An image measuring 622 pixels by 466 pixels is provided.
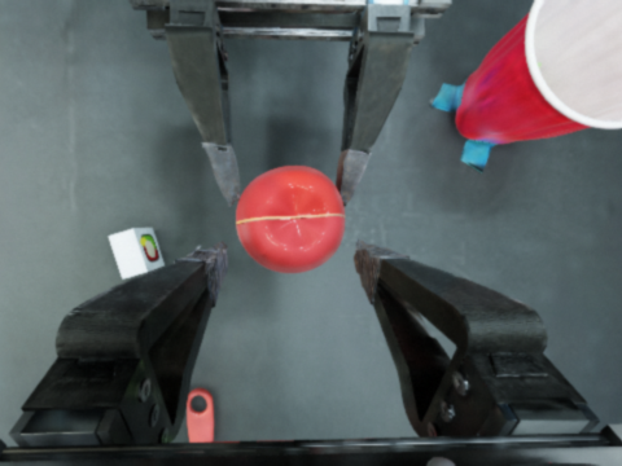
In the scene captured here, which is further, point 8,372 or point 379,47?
point 8,372

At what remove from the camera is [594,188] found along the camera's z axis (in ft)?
1.00

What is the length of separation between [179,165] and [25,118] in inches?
5.62

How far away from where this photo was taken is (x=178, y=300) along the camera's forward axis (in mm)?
88

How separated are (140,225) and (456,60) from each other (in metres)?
0.33

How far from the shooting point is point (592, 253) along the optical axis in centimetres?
30.7

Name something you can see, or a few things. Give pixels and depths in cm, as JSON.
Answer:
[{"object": "red toy apple", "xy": [314, 188], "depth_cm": 12.6}]

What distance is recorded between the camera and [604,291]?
0.31 metres

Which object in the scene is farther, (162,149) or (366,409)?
(366,409)

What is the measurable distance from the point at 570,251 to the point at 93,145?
1.498 ft

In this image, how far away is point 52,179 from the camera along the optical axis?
24.7cm

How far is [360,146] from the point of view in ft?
0.49

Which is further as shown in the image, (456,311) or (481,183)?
(481,183)

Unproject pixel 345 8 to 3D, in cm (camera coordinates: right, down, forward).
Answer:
(1.5, -10.6, 14.1)

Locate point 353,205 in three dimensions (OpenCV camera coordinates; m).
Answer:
(0.037, -0.026, 0.279)

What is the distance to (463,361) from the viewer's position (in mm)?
76

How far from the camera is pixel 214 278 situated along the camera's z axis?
12.1 cm

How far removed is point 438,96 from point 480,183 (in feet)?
0.29
